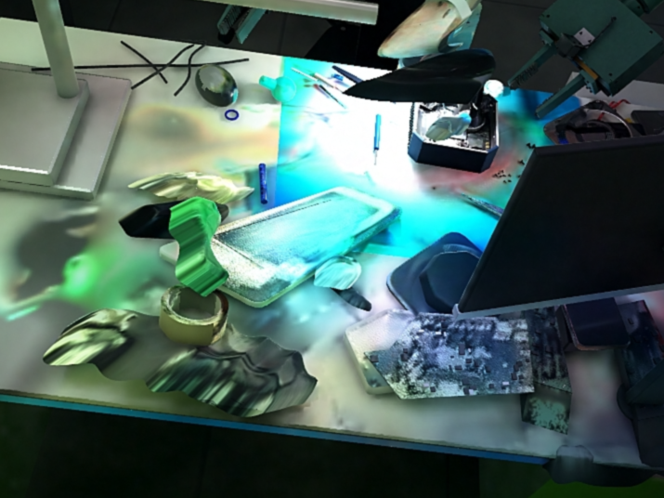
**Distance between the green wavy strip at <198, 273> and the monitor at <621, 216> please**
0.471 m

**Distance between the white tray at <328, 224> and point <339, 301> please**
0.111 m

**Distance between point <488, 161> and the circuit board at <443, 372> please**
0.353 m

